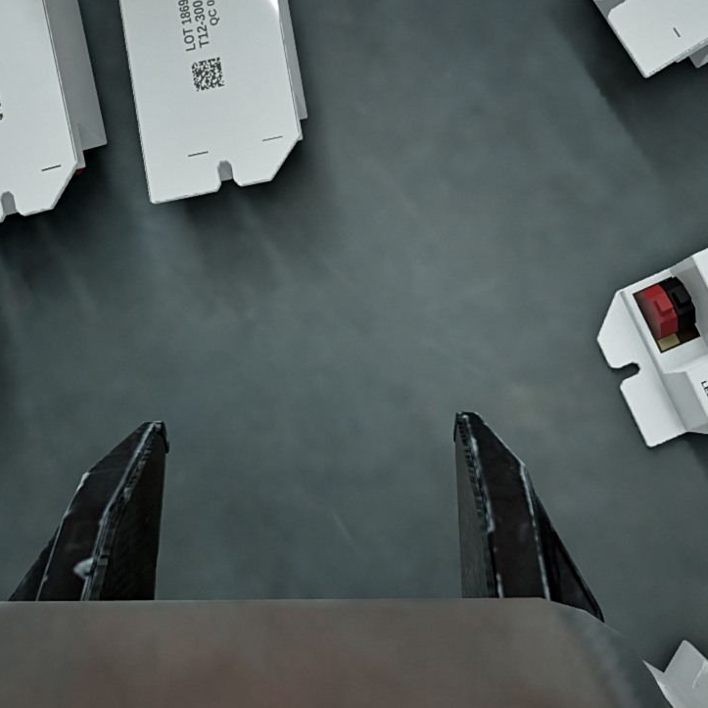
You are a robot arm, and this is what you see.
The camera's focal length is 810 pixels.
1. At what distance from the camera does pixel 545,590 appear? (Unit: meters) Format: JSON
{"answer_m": 0.102}
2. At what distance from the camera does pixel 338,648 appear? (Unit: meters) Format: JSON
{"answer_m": 0.030}
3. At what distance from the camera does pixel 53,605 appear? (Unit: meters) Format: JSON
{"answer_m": 0.033}
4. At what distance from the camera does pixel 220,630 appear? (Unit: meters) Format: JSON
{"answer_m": 0.031}
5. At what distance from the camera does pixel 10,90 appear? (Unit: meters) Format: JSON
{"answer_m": 0.208}
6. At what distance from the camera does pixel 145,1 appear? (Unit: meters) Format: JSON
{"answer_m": 0.206}
